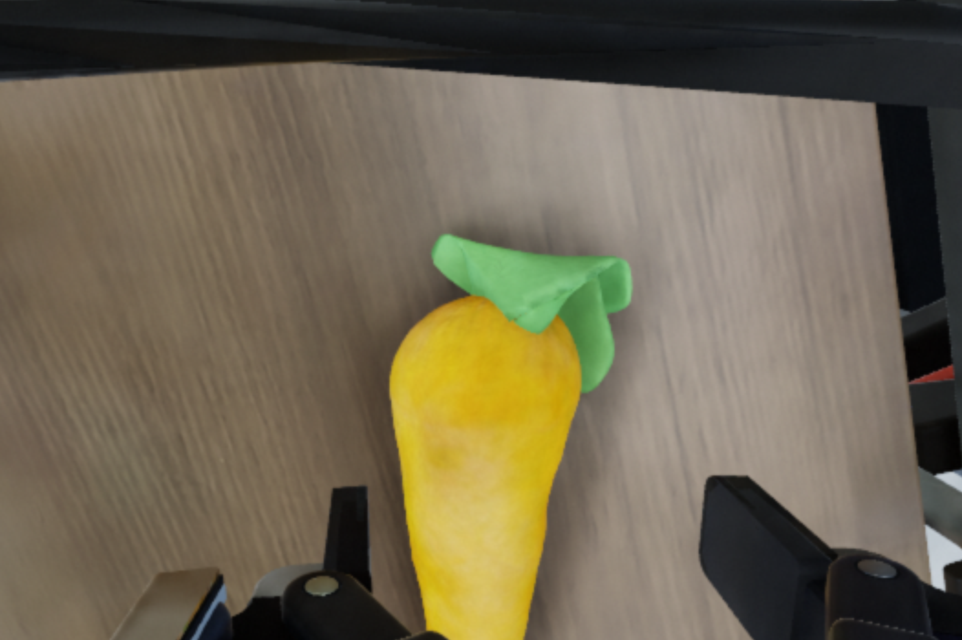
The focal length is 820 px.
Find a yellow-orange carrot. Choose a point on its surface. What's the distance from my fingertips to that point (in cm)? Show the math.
Where the fingertips would meet: pixel (529, 507), depth ≈ 17.1 cm
Yellow-orange carrot: pixel (487, 520), depth ≈ 18.1 cm
Forward = object depth - fingertip depth = 18.1 - 17.1 = 1.0 cm
Right of the fingertips ≈ -0.7 cm
Down from the fingertips ≈ 0.4 cm
Straight-line distance = sqrt(forward^2 + right^2 + down^2) = sqrt(1.0^2 + (-0.7)^2 + 0.4^2) = 1.3 cm
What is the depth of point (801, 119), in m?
0.195
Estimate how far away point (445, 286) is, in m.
0.203
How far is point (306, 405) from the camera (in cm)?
21.1
